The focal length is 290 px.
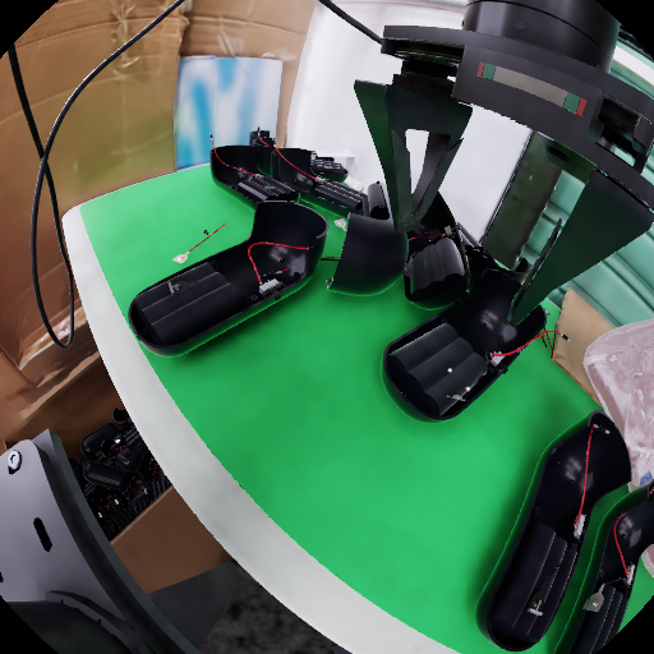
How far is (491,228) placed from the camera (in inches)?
13.58

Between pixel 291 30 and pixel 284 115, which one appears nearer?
pixel 291 30

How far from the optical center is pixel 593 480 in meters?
0.113

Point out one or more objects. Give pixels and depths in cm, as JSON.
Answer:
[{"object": "black power cable", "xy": [46, 166], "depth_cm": 10.7}, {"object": "black curved shell", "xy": [359, 266], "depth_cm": 17.4}, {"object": "black battery holder", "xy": [445, 355], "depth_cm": 15.3}]

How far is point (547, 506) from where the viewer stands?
0.118m

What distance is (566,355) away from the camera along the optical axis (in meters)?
0.217

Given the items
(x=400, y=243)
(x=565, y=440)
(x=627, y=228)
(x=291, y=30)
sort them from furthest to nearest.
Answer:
1. (x=291, y=30)
2. (x=400, y=243)
3. (x=565, y=440)
4. (x=627, y=228)

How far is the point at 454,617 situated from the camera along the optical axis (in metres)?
0.078

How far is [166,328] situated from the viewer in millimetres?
131

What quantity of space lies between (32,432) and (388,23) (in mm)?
1039

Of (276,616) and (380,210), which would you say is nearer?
(380,210)

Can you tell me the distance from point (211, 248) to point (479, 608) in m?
0.293

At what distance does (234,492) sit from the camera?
11.2 centimetres

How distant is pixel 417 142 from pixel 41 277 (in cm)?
56.8

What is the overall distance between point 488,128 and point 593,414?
351 millimetres

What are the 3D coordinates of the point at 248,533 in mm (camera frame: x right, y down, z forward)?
(-34, 89, 101)

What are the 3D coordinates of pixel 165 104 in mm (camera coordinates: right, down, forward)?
(-211, -292, 261)

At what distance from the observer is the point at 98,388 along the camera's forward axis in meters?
0.553
